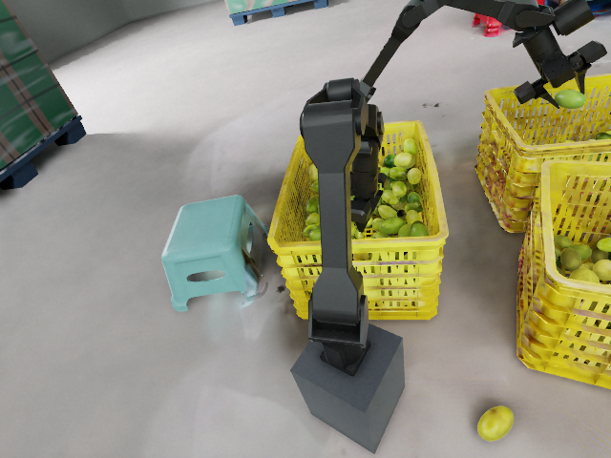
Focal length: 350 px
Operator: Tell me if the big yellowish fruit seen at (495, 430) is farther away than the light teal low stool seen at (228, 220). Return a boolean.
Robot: false
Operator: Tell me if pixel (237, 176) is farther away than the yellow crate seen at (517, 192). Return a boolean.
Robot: true
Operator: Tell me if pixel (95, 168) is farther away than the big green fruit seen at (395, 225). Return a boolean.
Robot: true
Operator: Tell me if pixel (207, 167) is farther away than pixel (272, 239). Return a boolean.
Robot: true
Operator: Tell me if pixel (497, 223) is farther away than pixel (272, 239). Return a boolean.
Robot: true
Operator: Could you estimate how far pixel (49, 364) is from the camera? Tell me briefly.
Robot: The depth is 37.4 in.
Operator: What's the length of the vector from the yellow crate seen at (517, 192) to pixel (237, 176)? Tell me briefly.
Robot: About 40.5 in.
